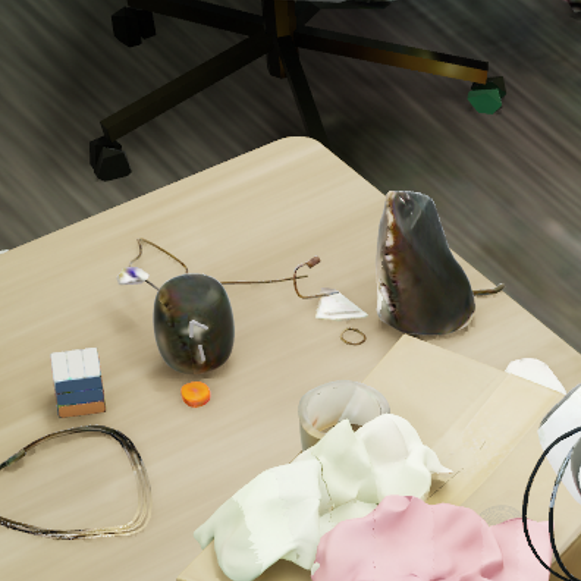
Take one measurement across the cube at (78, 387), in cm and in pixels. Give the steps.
Real size ≈ 7.8 cm
Endpoints: (73, 350), (82, 415)
Size in the image = √((82 - 73)² + (415 - 350)²) = 66 px
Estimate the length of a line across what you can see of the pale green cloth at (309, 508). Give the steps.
Real size ≈ 25.4 cm
Endpoints: (220, 567), (419, 438)
Size in the image = √((419 - 220)² + (567 - 438)²) = 237 px
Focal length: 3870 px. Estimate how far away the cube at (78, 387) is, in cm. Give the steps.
Depth = focal length · real size / size in the image = 3870 · 7.8 / 66 = 457.4 cm
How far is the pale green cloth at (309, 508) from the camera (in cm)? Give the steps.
Depth = focal length · real size / size in the image = 3870 · 25.4 / 237 = 414.8 cm
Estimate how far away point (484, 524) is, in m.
3.970
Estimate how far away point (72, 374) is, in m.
4.569
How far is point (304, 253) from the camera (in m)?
4.850
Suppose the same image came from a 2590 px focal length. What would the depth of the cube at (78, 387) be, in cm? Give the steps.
Depth = focal length · real size / size in the image = 2590 · 7.8 / 66 = 306.1 cm
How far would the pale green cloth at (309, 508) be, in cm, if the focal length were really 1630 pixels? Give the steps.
Depth = focal length · real size / size in the image = 1630 · 25.4 / 237 = 174.7 cm
